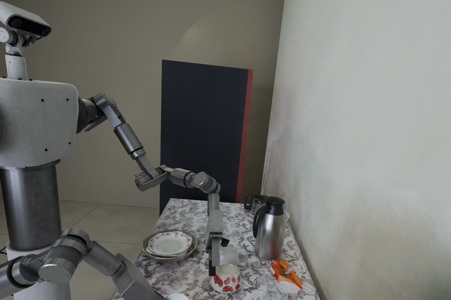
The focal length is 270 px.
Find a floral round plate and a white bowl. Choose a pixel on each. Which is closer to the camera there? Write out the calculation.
Floral round plate: at (181, 241), depth ≈ 121.1 cm
White bowl: at (231, 276), depth ≈ 96.1 cm
Depths: 96.1 < 121.1
Closer: white bowl
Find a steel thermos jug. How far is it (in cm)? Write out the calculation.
Location: (268, 224)
Edges: (269, 205), (269, 260)
Span in the image = 260 − 205 = 55 px
Physical span ≈ 25.0 cm
Depth = focal length × physical span / span in the image = 270 × 25.0 / 55 = 122.7 cm
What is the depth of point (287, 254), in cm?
123.1
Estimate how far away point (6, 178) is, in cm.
77.7
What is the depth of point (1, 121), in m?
0.629
